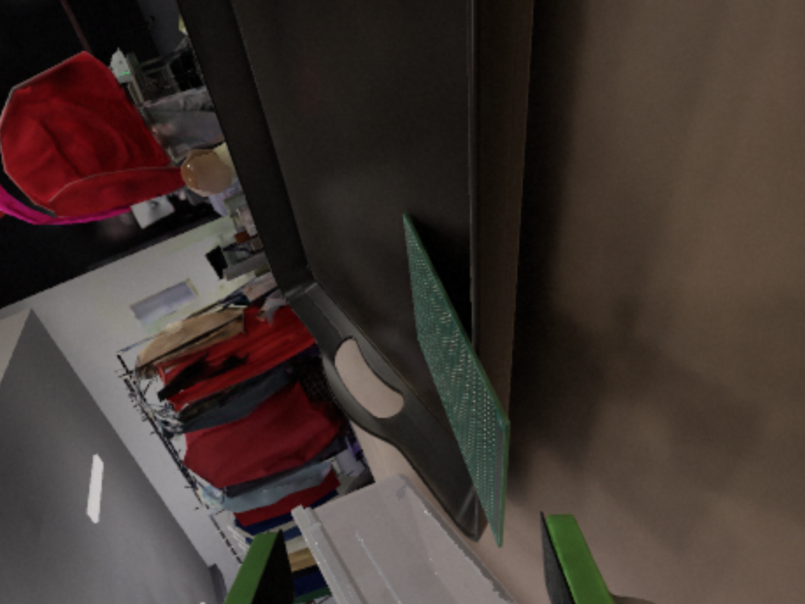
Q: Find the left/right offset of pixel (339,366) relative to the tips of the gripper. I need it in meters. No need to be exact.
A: left: 0.08 meters
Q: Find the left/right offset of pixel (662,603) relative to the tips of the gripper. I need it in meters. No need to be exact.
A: right: 0.10 meters
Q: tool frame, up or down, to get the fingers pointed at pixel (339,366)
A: down
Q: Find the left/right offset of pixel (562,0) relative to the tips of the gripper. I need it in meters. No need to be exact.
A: right: 0.03 meters
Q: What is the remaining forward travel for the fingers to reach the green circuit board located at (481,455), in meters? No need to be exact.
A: 0.04 meters
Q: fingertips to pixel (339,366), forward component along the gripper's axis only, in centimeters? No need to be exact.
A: 38 centimeters
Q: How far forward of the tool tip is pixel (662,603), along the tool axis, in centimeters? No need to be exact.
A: 4 centimeters
